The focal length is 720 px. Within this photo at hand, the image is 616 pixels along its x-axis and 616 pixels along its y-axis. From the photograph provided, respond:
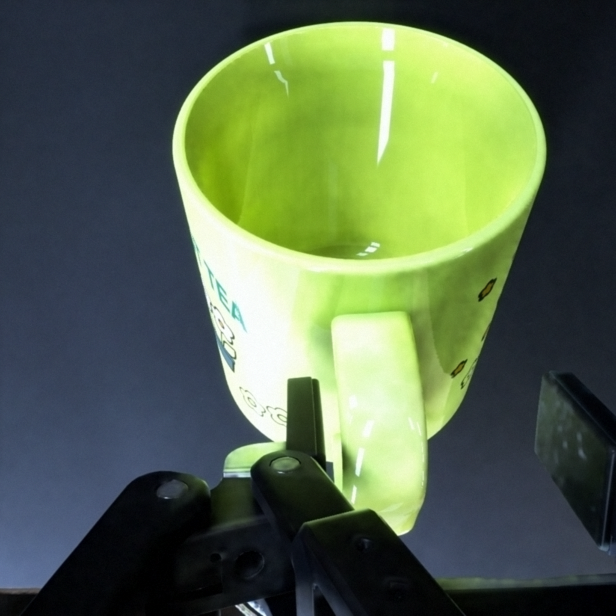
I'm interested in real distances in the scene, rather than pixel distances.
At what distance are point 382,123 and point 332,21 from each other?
0.033 m

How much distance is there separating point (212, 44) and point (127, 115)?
3.6cm

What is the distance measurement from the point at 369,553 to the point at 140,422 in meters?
0.289

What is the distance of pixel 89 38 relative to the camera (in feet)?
0.632

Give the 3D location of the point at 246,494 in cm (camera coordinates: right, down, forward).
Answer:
(-1.0, 3.2, 12.2)

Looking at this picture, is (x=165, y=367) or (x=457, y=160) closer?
(x=457, y=160)

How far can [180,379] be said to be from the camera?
1.089 feet

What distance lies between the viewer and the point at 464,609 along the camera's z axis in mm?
90

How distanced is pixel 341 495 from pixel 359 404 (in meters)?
0.032

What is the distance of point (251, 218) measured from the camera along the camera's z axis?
222mm

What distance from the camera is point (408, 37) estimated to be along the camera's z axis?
0.617 feet

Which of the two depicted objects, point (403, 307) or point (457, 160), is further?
point (457, 160)

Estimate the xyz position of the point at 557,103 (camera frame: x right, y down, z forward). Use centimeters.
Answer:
(7.5, -6.2, 21.6)

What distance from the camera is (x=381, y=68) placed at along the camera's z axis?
0.196 meters

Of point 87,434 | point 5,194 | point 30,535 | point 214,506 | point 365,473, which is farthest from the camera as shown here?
point 30,535

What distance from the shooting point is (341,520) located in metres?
0.097

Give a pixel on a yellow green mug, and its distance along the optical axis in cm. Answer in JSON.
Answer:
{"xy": [317, 160], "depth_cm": 22.2}

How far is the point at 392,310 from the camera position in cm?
15.2
